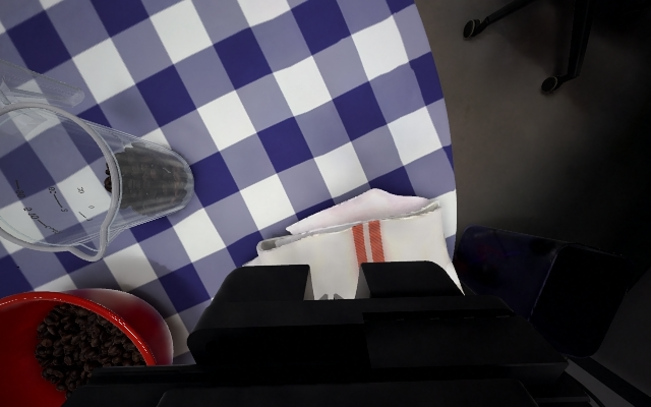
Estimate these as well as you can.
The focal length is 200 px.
<question>The desk chair at (585, 12) from the clear plastic measuring cup at (39, 132), distance? Answer in cm. Just the number.</question>
<answer>142.5</answer>
<question>How long would a straight line from the point at (81, 65) to the point at (507, 204) be? Answer in cm. Just the number.</question>
<answer>133.7</answer>
<question>Distance of the clear plastic measuring cup at (39, 132) from the lens? Answer in cm. Just the number.</question>
<answer>12.6</answer>
<question>Tell me the distance from the viewpoint to the point at (507, 204). Answer in cm. Just the number.</question>
<answer>94.9</answer>
<question>Based on this photo, what's the distance between the point at (544, 172) and the point at (196, 8)? Answer in cm. Just the number.</question>
<answer>137.0</answer>
<question>Depth to the desk chair at (585, 12), please. Answer in cm. Just the number.</question>
<answer>72.1</answer>
<question>Next: the point at (544, 172) or the point at (196, 8), which is closer to the camera?</question>
<answer>point at (196, 8)</answer>
<question>Distance of the point at (526, 40) from the lens? Answer in cm. Just the number.</question>
<answer>86.7</answer>
